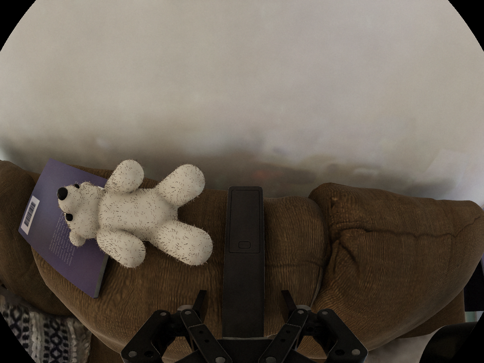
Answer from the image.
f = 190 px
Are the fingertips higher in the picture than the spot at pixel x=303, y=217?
No
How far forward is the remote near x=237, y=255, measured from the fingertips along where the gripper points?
17 mm
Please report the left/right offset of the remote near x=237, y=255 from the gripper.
Left: 6 mm
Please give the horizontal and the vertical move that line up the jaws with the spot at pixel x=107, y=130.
Left: 279 mm, up: 228 mm
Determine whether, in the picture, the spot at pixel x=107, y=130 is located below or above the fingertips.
Above
